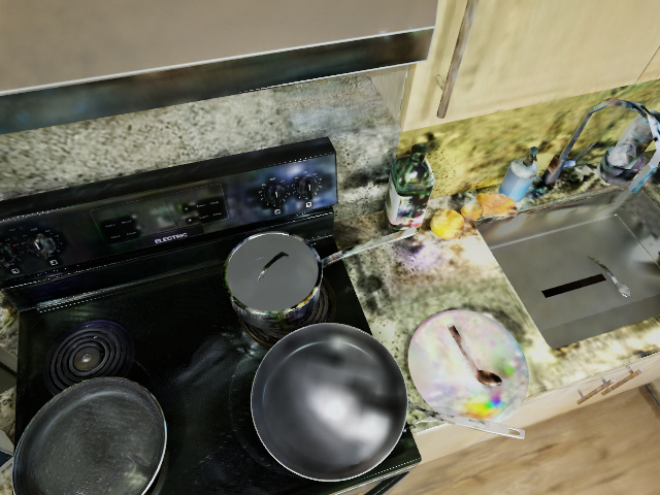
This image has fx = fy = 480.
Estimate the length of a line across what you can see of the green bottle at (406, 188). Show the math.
Real span ≈ 11.6 cm
Edge pixels: (387, 185), (430, 193)
Span in the image = sqrt((430 - 387)^2 + (193 - 185)^2) = 44 px
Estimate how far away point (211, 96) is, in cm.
38.1
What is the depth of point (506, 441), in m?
1.904
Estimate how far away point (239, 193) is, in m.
1.009
